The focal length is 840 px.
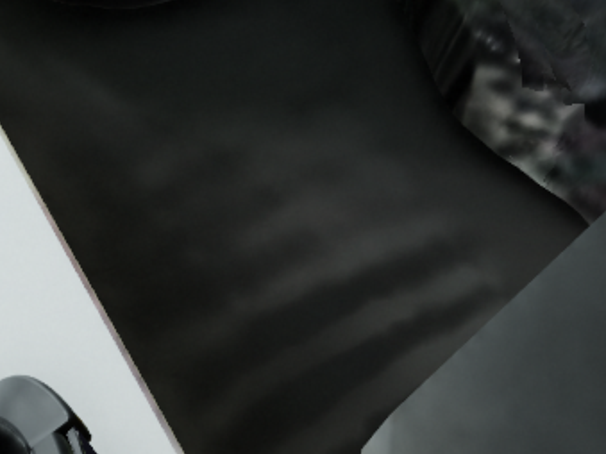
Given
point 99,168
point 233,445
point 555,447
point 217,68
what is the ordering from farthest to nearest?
point 217,68 > point 99,168 > point 233,445 > point 555,447

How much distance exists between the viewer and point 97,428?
0.408 ft

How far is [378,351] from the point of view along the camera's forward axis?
1.340 feet

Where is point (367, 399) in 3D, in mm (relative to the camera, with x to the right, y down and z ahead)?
(29, 79, 387)

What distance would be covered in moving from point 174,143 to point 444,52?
0.184 metres

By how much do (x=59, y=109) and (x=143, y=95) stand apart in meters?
0.056

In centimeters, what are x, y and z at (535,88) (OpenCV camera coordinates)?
(13.2, -7.9, 48.7)

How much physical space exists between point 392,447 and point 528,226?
43.4 cm

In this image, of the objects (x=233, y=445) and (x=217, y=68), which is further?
(x=217, y=68)

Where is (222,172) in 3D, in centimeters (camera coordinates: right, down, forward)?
(-4.8, -3.3, 50.2)

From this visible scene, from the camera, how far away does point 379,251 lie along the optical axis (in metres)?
0.459

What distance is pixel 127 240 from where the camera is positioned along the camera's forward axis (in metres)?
0.456

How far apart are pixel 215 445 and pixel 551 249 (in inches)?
8.54

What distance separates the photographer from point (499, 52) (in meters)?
0.503

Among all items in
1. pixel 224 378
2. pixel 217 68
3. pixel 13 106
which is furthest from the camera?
pixel 217 68

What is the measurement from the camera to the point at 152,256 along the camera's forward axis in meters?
0.448

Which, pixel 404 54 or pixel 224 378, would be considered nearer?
pixel 224 378

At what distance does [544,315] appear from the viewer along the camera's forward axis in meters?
0.034

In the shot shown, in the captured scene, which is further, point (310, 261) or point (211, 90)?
point (211, 90)

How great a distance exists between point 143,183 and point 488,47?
0.222 m

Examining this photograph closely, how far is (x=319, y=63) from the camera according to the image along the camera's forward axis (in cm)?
59.5

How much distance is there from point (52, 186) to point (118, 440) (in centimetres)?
38.6

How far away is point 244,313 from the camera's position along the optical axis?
0.422m
